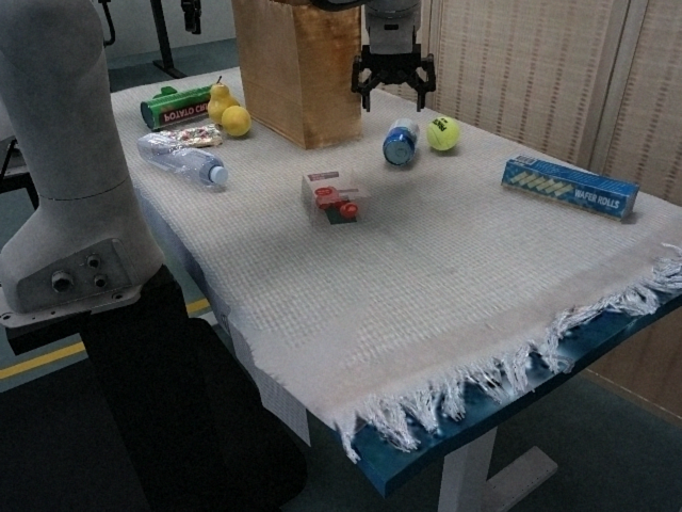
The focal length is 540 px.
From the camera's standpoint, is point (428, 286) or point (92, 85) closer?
point (92, 85)

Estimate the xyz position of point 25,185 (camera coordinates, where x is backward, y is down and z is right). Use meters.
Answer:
(-1.028, -0.136, -0.606)

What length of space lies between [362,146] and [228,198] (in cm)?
33.9

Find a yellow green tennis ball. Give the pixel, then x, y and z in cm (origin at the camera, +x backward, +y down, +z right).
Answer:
[440,133], at (-107.1, -24.4, 19.9)

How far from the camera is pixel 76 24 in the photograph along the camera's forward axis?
1.615 feet

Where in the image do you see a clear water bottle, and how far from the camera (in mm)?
[172, 152], 1015 mm

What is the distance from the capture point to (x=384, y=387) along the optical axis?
1.930ft

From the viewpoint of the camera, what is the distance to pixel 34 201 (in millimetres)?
1065

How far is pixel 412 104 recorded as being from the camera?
1.360 m

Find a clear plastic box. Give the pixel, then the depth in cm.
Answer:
(318,192), 86.4 cm

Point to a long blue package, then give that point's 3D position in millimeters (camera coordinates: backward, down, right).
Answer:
[542,182], at (-918, -125, 346)

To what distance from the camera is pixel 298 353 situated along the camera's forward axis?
63.5cm

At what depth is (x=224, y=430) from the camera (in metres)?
1.238

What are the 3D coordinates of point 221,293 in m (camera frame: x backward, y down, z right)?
(-0.735, 0.052, -0.165)

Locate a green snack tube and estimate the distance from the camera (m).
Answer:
(160, 110), 1.231 m

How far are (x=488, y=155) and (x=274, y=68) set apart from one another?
48.1 centimetres

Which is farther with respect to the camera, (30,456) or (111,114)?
(30,456)

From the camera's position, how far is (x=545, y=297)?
0.709 meters

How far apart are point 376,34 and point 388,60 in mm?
43

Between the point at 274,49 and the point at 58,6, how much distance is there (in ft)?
2.167

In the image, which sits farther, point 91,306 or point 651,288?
point 651,288

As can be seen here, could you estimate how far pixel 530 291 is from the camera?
72.0cm
